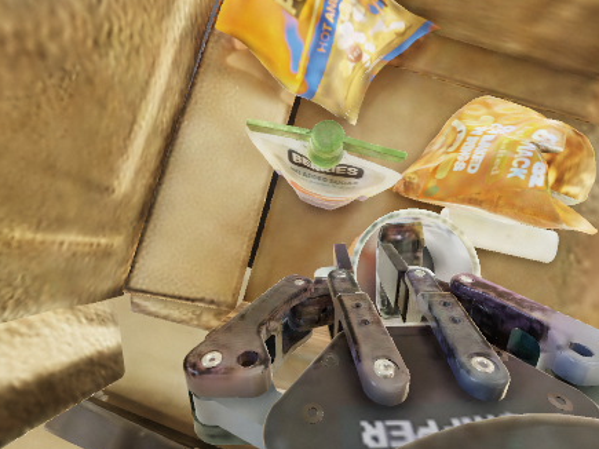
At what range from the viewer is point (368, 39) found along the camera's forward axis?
20.8 cm

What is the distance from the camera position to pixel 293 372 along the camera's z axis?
0.149m

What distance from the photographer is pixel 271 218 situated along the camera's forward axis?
23.8 cm

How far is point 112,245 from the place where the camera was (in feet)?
0.597

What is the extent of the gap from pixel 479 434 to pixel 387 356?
1.49 inches

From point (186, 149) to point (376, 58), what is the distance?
163mm

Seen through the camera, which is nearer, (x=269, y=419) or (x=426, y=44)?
(x=269, y=419)

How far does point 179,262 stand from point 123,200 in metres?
0.058

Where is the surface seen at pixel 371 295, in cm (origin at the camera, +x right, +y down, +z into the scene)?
(6.0, 5.9, 22.6)

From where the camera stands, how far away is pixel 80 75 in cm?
12.9

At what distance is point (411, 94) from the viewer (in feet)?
0.811

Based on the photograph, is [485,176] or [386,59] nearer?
[485,176]

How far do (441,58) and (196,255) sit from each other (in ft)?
0.887

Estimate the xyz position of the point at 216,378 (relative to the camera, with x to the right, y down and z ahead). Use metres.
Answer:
(-0.021, 0.040, 0.075)

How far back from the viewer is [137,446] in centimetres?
52.4

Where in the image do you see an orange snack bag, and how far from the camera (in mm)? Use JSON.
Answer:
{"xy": [506, 138], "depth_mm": 173}

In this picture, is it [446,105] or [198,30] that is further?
[446,105]

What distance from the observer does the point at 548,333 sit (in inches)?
3.25
